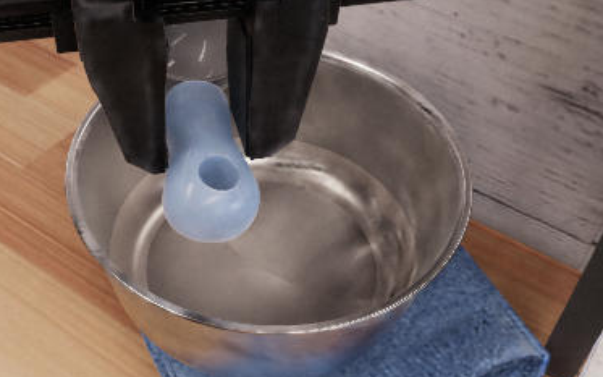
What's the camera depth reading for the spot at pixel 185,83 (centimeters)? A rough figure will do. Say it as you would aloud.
Twenty-one centimetres
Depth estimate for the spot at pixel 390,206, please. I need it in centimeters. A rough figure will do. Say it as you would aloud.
Twenty-nine centimetres
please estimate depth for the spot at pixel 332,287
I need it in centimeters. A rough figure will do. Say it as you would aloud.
Twenty-seven centimetres
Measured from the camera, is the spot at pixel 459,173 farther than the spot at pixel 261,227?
No
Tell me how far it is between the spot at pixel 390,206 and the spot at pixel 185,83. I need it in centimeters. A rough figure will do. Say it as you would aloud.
Ten centimetres
